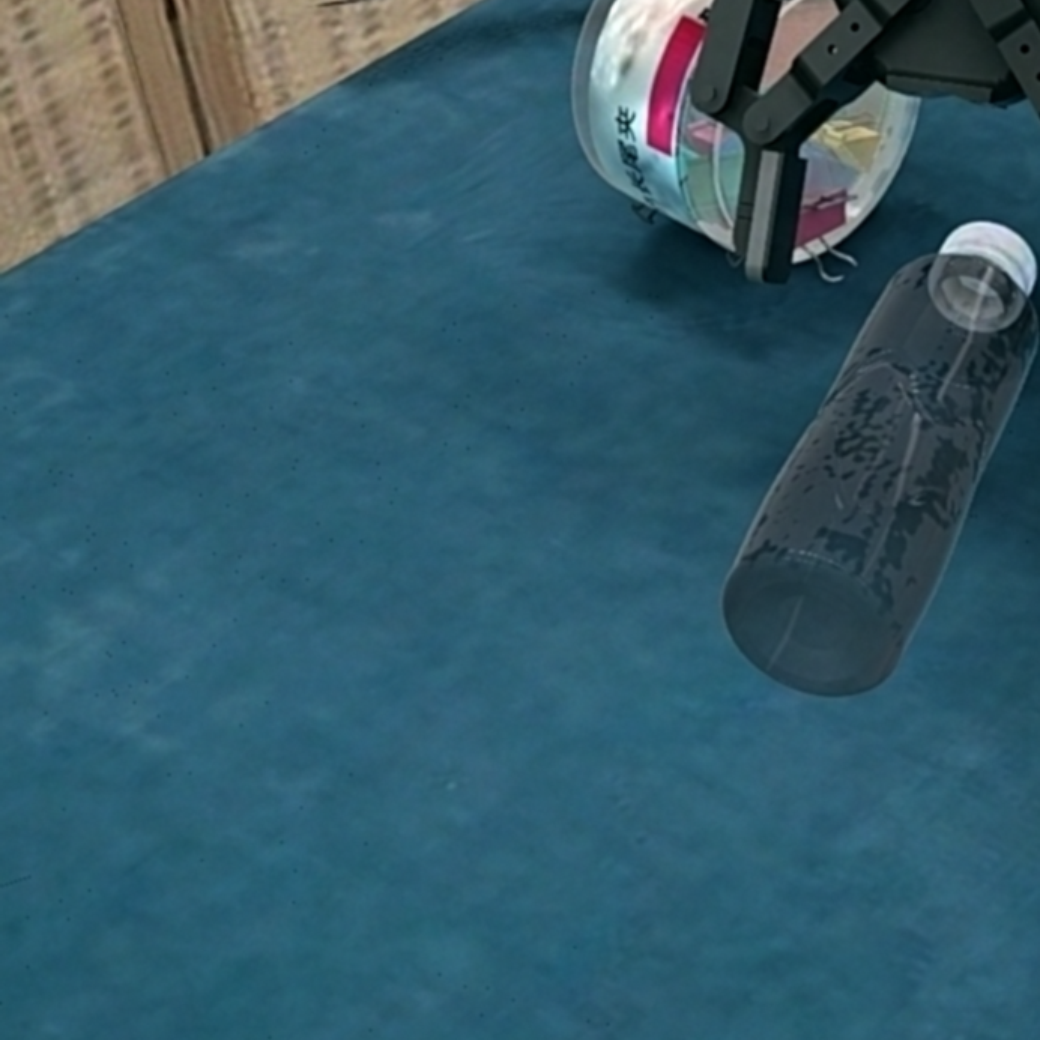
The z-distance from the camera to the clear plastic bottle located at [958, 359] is 73 centimeters.
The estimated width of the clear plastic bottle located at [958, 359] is 5 centimeters.
